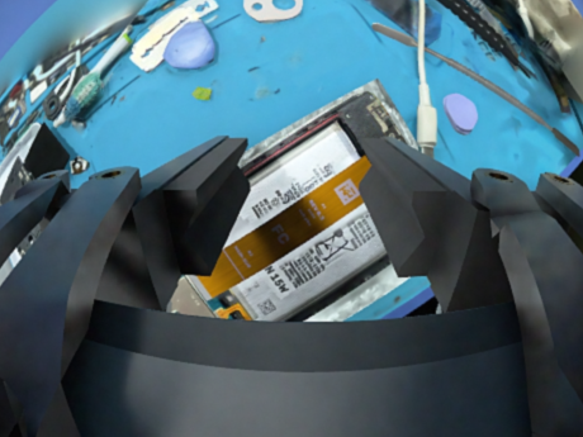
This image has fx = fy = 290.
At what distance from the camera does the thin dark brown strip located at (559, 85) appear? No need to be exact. I'd say 5 in.
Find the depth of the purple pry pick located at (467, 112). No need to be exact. Approximately 5 in.
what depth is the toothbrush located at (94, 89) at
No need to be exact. Maybe 5 in.
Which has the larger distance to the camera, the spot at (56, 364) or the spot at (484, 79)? I'd go with the spot at (484, 79).
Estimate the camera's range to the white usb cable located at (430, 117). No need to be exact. I'd say 5 in.
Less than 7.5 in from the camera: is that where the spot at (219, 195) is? Yes.
